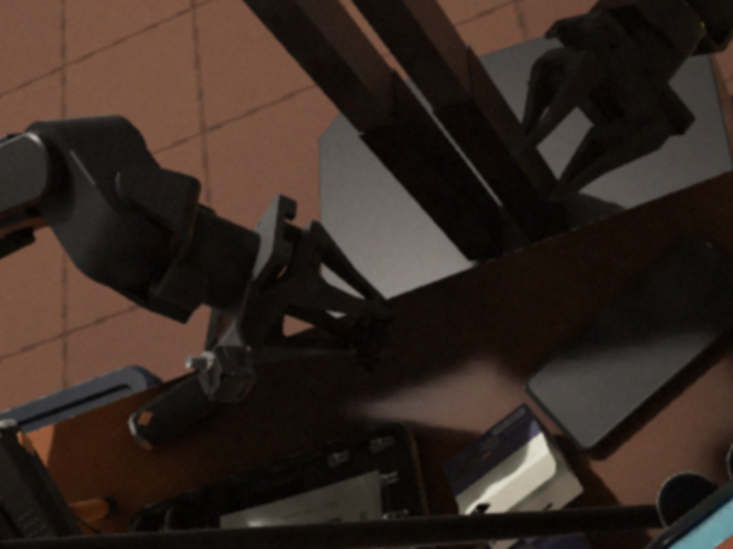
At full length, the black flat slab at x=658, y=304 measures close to 7 in.
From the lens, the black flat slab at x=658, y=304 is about 34 in away.
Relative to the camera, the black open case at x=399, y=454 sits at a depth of 35 in.
